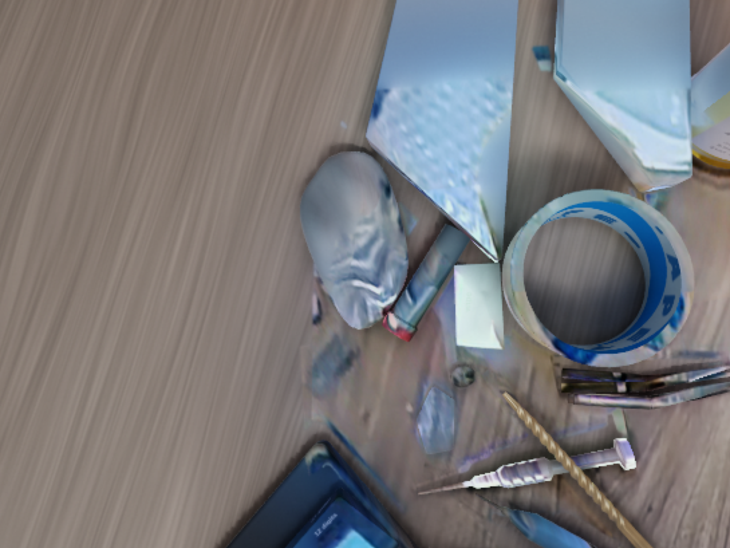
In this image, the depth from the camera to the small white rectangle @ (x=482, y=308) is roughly 29cm.
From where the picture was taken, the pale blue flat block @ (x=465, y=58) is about 28cm away.
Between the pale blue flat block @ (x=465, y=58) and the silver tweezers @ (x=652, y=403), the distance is 23cm.
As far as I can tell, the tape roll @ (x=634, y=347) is 24cm from the camera.
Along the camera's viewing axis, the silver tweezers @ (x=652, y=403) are 27cm out.
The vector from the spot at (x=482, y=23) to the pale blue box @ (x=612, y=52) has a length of 8cm.
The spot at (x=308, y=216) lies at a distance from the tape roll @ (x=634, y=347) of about 19cm.
